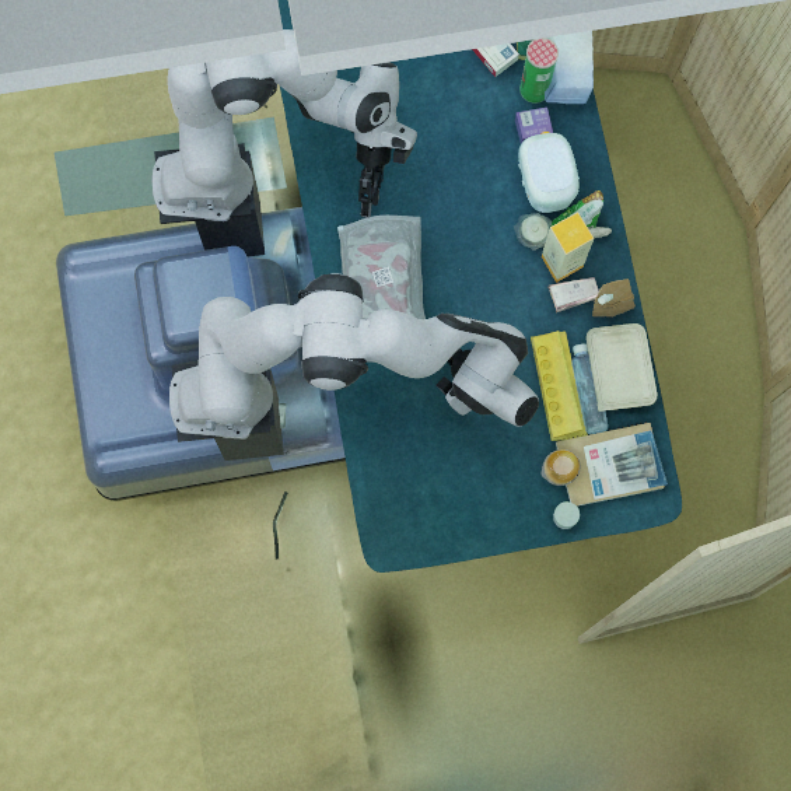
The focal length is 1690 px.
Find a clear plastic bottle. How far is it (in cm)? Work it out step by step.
Pixel: (590, 399)
Opposite edges: (581, 351), (597, 432)
Span in the image = sqrt((597 - 581)^2 + (432 - 351)^2) = 83 px
True span: about 18.3 cm
Depth = focal length * true span / span in the image = 1690 * 18.3 / 83 = 372.6 cm
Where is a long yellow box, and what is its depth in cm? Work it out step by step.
Pixel: (553, 374)
Opposite edges: (547, 334), (569, 439)
Span in the image = sqrt((569 - 547)^2 + (439 - 334)^2) = 107 px
True span: about 24.0 cm
Depth = focal length * true span / span in the image = 1690 * 24.0 / 107 = 379.1 cm
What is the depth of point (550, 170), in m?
3.72
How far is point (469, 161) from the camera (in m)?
3.85
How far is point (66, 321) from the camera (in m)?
4.12
